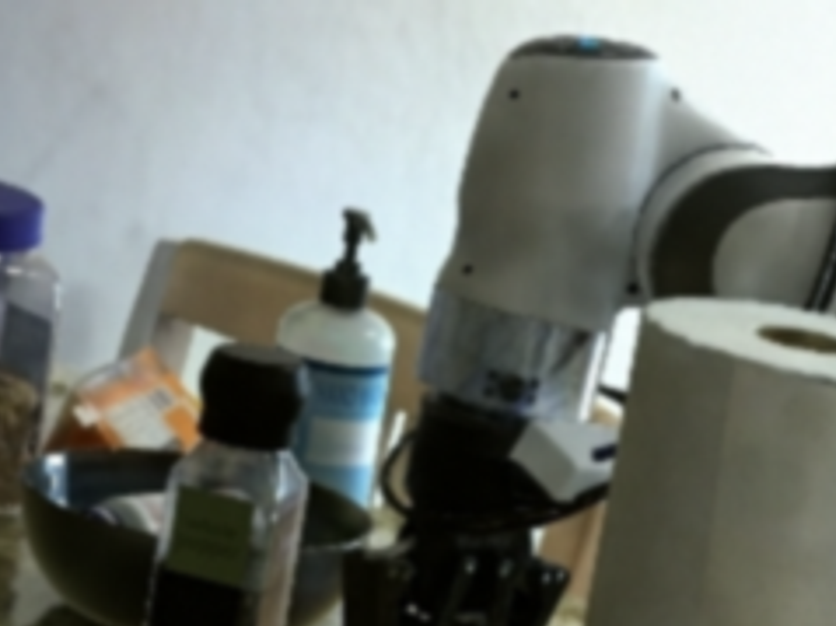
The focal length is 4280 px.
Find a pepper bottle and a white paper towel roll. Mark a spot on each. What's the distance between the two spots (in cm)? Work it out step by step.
Pepper bottle: pixel (229, 624), depth ≈ 208.5 cm
White paper towel roll: pixel (830, 606), depth ≈ 179.8 cm
Difference in the image plane ≈ 30.4 cm
Depth difference = 208.5 - 179.8 = 28.7 cm
Distance = √(difference in the image plane² + depth difference²) = √(30.4² + 28.7²) = 41.8 cm
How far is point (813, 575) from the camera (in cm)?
179.2
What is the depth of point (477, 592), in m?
2.074
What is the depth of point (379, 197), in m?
3.064
